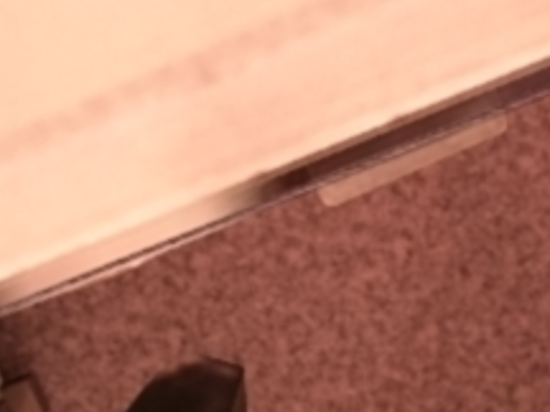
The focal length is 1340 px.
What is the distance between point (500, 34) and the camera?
19.0cm

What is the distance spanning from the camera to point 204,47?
0.20 meters

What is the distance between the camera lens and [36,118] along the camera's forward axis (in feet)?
0.66

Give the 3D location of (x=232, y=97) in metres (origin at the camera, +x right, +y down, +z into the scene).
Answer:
(-0.006, -0.016, 0.197)

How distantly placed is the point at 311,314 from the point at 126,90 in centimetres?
67.5

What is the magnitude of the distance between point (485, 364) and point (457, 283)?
0.189 feet

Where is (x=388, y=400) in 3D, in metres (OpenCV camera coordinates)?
(0.074, 0.128, 0.871)

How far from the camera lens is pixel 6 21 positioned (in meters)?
0.20

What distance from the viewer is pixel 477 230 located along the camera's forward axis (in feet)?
2.76

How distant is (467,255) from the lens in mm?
846

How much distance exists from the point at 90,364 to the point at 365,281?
191mm

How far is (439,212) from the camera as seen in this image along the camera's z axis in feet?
2.77

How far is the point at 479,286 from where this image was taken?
848mm

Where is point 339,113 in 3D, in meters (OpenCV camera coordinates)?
(0.009, -0.014, 0.195)

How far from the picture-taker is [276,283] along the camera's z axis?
867 millimetres
